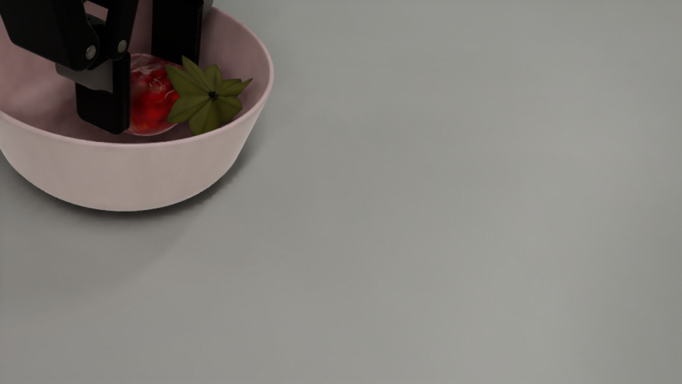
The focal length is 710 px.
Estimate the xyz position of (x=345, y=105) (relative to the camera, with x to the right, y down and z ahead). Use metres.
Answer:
(0.002, -0.046, 0.372)

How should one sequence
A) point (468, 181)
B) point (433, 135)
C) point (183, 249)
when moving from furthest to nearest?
point (433, 135) → point (468, 181) → point (183, 249)

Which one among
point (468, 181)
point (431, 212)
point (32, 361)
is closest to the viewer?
point (32, 361)

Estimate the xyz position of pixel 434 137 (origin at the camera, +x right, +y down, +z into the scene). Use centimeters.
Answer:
(4.8, -2.8, 36.6)

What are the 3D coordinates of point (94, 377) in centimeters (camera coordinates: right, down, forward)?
(-7.9, 5.9, 22.8)

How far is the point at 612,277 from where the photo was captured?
312 mm

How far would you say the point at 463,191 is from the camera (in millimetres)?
337

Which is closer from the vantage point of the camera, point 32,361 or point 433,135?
point 32,361

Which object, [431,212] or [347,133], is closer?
[431,212]

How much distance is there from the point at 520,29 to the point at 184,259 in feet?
1.017

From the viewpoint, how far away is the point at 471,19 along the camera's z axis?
0.478 m

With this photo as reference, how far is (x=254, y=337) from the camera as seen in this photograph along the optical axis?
0.251 m

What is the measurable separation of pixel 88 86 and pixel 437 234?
15.5 cm

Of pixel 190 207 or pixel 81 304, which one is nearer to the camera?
pixel 81 304

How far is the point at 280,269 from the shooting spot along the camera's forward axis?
27.7cm

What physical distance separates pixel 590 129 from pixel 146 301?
268mm

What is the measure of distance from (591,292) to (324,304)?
0.388 feet

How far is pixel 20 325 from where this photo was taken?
0.776 feet

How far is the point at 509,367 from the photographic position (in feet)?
0.865

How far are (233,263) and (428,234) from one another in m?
0.087

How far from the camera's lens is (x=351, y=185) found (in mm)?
324

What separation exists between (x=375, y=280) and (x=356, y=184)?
0.058 m

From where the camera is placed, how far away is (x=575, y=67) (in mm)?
456
